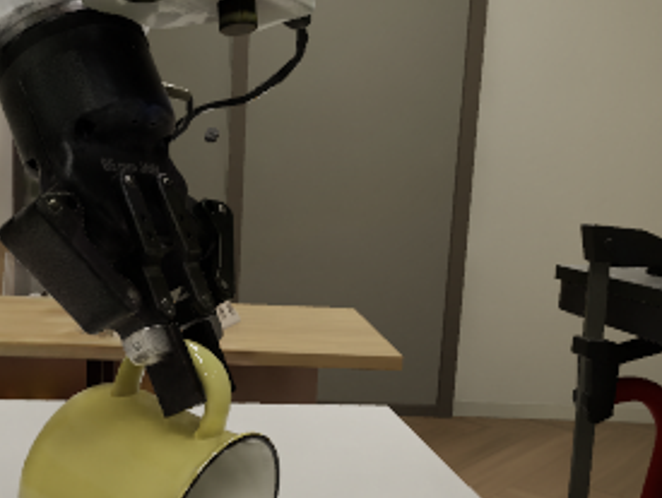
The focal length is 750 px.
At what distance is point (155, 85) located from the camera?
1.094ft

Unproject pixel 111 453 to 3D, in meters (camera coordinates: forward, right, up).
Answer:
(0.304, -0.094, -0.088)

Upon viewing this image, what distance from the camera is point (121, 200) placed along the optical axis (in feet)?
1.03

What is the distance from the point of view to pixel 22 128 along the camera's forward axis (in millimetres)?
316

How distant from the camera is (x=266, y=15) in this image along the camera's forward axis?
36.8 centimetres

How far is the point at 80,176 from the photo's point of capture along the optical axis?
30.3 centimetres

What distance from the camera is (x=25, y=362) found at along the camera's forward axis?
2.07m

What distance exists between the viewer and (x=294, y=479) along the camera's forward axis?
23.95 inches

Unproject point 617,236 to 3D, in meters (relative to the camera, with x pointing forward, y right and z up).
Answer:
(0.599, 0.213, 0.007)

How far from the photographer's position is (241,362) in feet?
4.49

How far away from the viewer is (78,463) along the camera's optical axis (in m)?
0.30
